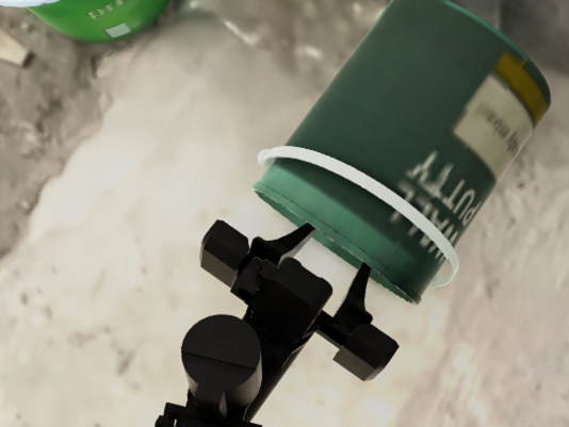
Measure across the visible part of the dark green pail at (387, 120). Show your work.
Real size: about 16.1 cm
Endpoints: (331, 81), (490, 194)
Size in the image = sqrt((490 - 331)^2 + (194 - 81)^2) = 195 px
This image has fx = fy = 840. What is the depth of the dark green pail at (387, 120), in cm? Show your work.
Distance from the camera = focal length * real size / size in the image = 840 * 16.1 / 195 = 69.4 cm
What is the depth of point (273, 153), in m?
0.684
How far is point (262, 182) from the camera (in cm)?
70.0
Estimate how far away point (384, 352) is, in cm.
69.0
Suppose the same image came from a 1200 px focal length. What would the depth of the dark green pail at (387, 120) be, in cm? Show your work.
Distance from the camera = focal length * real size / size in the image = 1200 * 16.1 / 195 = 99.1 cm
